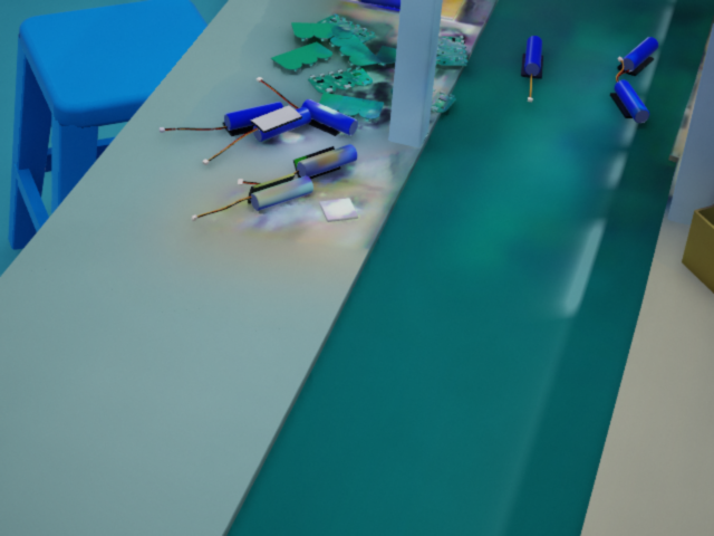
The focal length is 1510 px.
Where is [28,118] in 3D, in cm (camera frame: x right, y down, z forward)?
(-53.8, -24.4, 247.5)

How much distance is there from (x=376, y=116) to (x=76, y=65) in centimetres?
72.3

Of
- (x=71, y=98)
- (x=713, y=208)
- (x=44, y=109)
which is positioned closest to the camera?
(x=713, y=208)

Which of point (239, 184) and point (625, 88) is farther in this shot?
point (625, 88)

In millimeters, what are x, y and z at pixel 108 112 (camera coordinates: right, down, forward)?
(-366, -230, 2231)

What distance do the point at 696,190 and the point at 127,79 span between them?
99.7 centimetres

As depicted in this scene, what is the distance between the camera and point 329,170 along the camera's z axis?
165.6cm

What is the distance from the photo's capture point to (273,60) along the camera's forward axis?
1.827 metres

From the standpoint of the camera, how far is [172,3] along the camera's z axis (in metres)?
2.464

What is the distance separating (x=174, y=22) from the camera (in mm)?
2416

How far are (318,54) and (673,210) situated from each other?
491 millimetres

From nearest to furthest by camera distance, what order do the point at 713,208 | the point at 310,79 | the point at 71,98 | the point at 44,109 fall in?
the point at 713,208 → the point at 310,79 → the point at 71,98 → the point at 44,109

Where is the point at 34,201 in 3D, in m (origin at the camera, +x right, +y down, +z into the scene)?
(-0.530, -0.109, 2.479)

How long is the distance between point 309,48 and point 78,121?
50.9cm

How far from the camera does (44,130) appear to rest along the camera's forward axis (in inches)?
98.60

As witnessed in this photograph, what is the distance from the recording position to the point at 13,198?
8.543ft

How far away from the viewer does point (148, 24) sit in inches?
94.82

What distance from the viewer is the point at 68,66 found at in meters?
2.293

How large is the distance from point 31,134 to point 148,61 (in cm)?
30.1

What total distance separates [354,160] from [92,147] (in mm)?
719

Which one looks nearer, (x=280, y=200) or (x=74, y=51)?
(x=280, y=200)

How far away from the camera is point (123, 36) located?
2373 mm

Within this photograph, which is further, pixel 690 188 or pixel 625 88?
pixel 625 88
